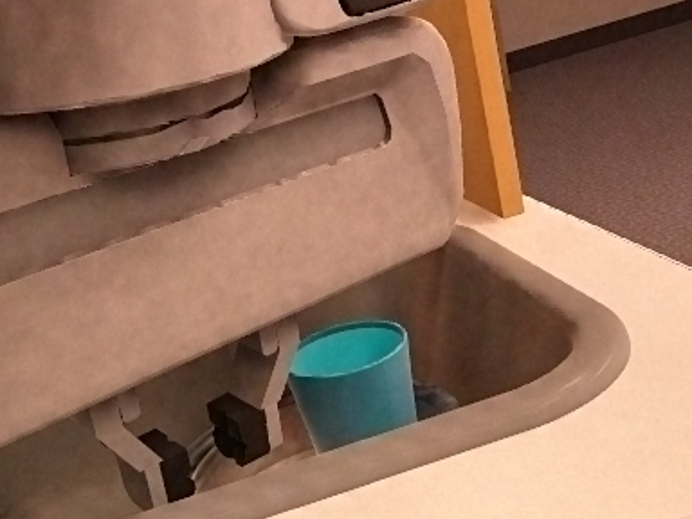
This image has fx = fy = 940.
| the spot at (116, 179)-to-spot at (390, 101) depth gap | 5 centimetres |
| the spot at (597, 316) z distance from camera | 25 centimetres |
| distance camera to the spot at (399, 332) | 31 centimetres |
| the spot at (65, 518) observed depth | 36 centimetres |
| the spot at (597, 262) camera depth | 30 centimetres |
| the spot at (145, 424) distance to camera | 37 centimetres |
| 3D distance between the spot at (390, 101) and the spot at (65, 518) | 21 centimetres |
